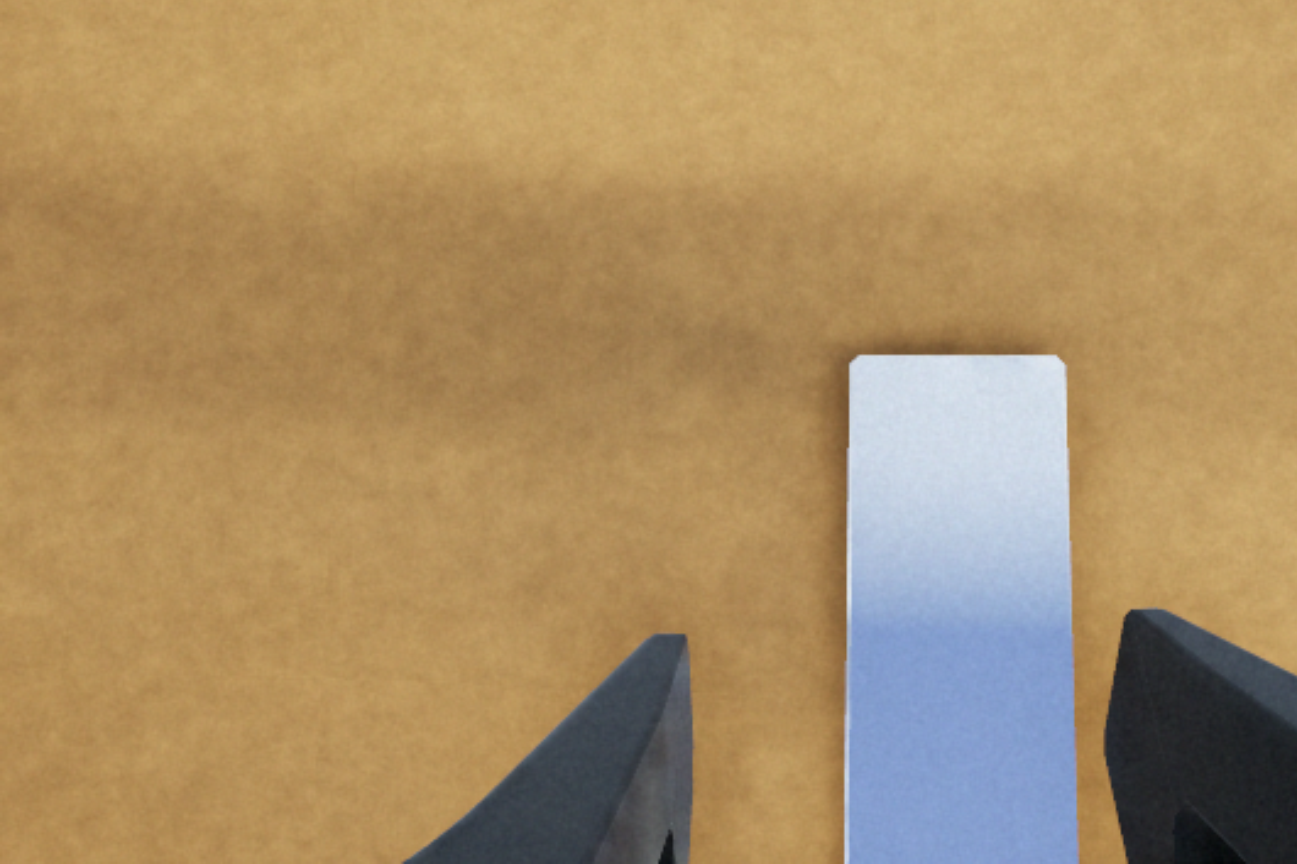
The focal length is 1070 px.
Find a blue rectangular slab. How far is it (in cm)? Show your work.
Location: (945, 652)
Edge pixels: (846, 609), (1071, 609)
Size in the image = 1071 - 846 = 225 px
Real size ≈ 2.3 cm
Distance = focal length * real size / size in the image = 1070 * 2.3 / 225 = 10.9 cm
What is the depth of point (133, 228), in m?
0.12
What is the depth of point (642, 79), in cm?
11.8
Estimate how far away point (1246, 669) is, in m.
0.07
